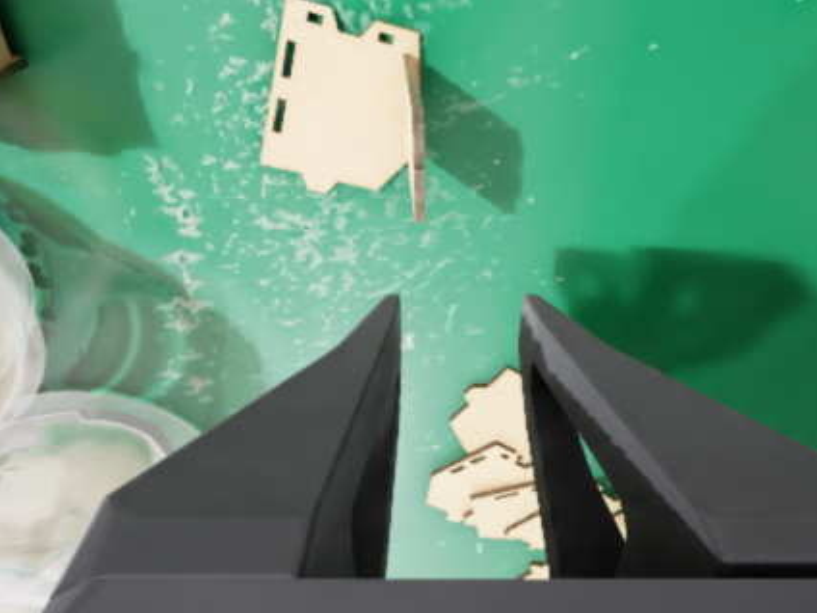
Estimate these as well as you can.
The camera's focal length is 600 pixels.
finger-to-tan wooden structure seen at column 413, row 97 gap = 6.0 cm.
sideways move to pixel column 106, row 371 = Left: 14.1 cm.
